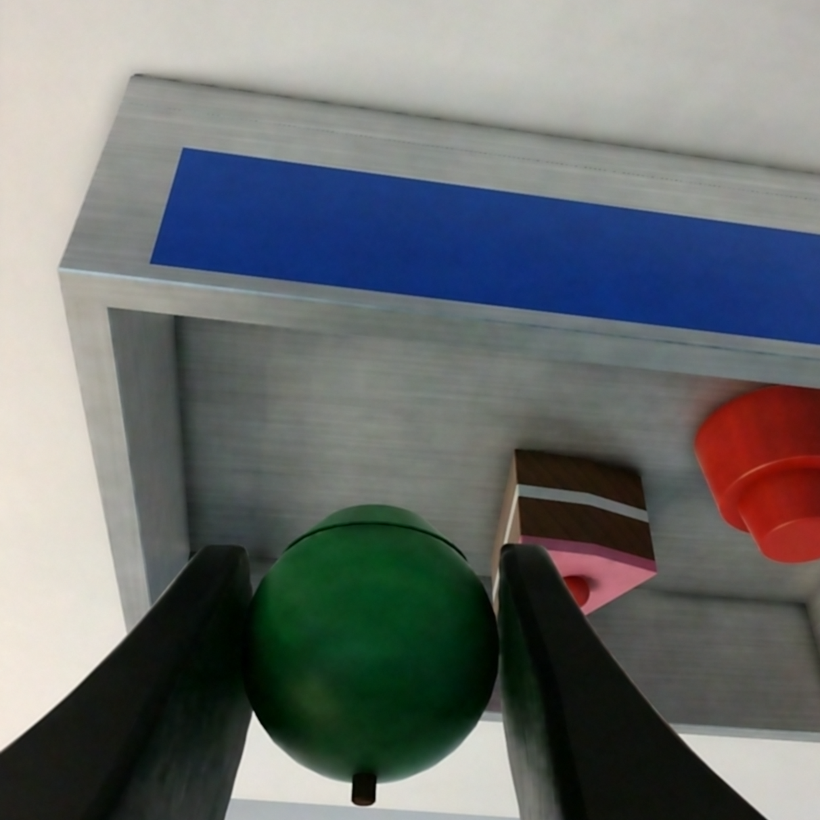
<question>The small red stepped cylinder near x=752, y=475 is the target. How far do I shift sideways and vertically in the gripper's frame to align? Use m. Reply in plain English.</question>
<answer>Shift 0.073 metres to the right and 0.015 metres down.</answer>
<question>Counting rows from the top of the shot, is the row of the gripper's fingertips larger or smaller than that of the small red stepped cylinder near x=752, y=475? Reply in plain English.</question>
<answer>The row number is larger for the gripper's fingertips.</answer>
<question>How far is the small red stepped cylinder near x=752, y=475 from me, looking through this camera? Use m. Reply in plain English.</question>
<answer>I'd say 0.189 metres.</answer>
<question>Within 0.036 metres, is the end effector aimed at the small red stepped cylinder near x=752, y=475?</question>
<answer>no</answer>
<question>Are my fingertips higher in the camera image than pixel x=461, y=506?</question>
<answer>No.</answer>
